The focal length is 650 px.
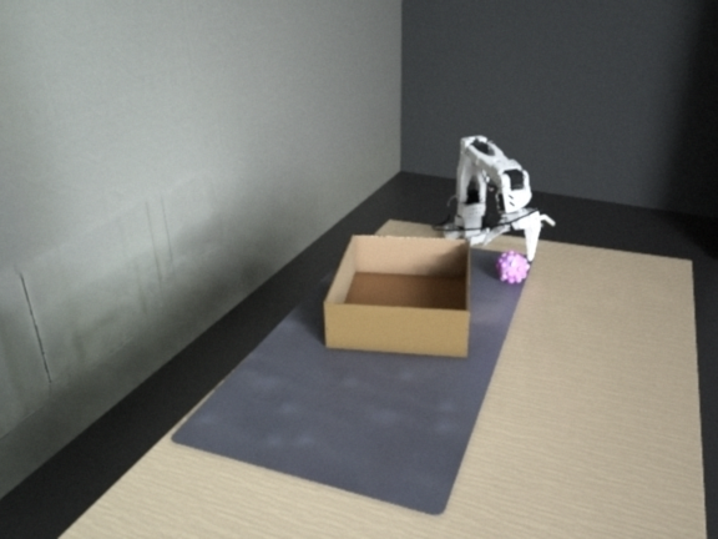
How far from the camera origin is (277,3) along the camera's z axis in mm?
2749

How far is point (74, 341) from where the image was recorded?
1.989m

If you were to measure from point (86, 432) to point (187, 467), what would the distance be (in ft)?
4.543

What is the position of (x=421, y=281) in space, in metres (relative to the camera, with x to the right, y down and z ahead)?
(0.129, 0.024, 1.345)

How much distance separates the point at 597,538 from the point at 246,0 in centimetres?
235.1

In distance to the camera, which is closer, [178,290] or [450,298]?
[450,298]

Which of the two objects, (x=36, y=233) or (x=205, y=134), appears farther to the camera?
(x=205, y=134)

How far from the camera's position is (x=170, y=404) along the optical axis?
219.8 centimetres

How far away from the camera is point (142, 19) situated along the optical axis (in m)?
2.045

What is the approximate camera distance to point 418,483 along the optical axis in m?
0.839

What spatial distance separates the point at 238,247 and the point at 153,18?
996 mm

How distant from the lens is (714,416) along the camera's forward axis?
2097mm

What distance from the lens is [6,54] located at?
1631 mm

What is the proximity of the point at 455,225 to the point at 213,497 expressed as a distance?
0.950 meters

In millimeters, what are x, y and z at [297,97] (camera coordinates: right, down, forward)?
(-287, -797, 3032)

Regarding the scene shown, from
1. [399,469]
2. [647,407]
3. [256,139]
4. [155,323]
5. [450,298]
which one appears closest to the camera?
[399,469]

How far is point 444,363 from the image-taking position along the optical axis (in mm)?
1082
